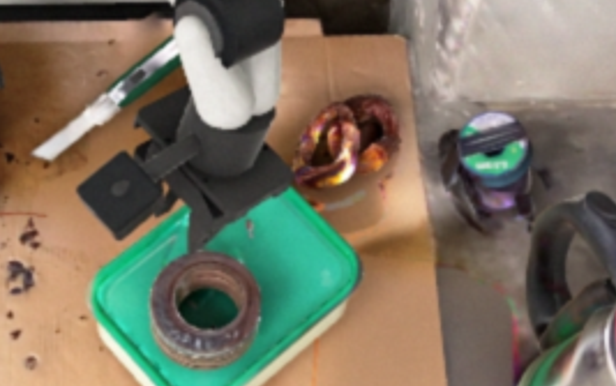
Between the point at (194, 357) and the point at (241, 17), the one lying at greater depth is the point at (194, 357).
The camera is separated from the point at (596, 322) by 1009 millimeters.
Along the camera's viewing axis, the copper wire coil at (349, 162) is 1241 millimeters out.
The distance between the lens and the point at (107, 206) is 901 millimeters.
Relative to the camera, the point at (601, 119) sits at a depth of 1322 millimeters.
